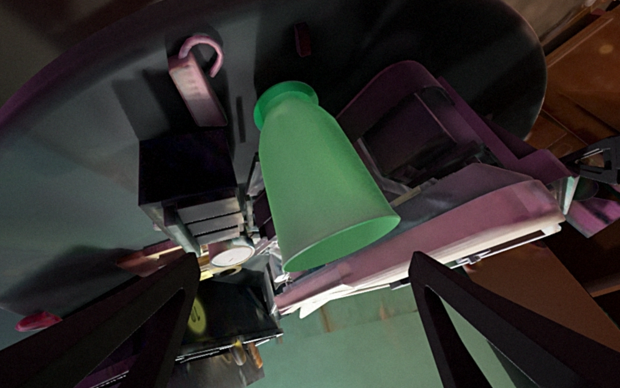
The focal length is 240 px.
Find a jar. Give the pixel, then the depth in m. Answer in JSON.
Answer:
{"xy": [220, 247], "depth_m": 0.277}

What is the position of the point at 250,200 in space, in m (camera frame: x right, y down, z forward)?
(-0.048, 0.005, 0.194)

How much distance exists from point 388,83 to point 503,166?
14.7 cm

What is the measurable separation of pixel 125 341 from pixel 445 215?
41.5 centimetres

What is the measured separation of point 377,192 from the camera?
0.142 metres

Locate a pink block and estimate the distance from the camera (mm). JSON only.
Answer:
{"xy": [181, 75], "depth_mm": 140}

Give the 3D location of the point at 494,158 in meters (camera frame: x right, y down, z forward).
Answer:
(0.170, -0.033, 0.220)

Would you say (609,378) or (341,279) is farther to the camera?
(341,279)

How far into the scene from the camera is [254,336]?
1.746 feet

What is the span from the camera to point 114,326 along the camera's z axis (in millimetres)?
61

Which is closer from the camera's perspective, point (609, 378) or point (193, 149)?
point (609, 378)

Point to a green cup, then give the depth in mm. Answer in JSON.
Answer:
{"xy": [332, 208], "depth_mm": 126}

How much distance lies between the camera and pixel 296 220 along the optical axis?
13.2cm

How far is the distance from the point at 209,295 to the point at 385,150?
0.447m

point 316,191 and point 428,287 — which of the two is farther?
point 316,191

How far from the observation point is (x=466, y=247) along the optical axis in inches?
6.14

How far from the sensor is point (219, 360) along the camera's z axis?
0.476 meters

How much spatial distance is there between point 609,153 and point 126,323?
548 millimetres

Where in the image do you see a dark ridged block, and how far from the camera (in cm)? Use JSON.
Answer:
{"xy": [199, 182], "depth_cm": 17.0}

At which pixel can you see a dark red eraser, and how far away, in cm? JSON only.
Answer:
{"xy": [305, 49], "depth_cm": 15.8}

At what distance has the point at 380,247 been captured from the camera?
0.193 m

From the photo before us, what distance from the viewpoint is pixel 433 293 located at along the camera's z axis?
3.84 inches
